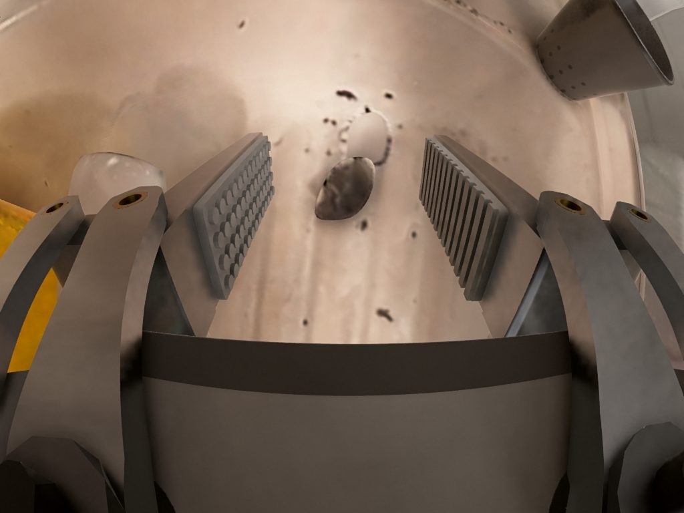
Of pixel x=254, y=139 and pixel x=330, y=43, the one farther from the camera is pixel x=330, y=43.
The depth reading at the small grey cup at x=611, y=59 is 0.079m.
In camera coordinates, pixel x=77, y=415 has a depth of 0.013m.
